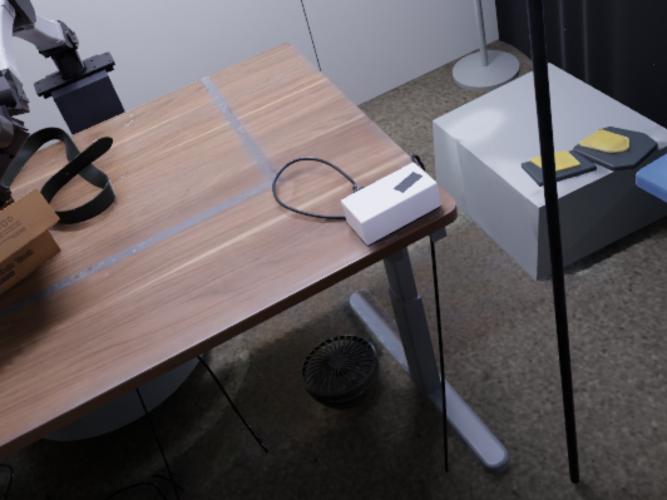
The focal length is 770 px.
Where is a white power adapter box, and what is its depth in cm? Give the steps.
Pixel: (381, 216)
Opposite edges: (347, 224), (432, 178)
Span in pixels = √((432 - 347)² + (224 - 178)²) = 97 px
True span ≈ 15.4 cm
Distance from the camera = focal length · true span / span in pixels = 770 · 15.4 / 97 = 122.2 cm
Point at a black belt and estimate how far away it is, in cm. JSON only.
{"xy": [83, 159], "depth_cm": 154.0}
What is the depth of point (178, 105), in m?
1.680
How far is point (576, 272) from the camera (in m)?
2.166
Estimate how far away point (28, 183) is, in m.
1.573
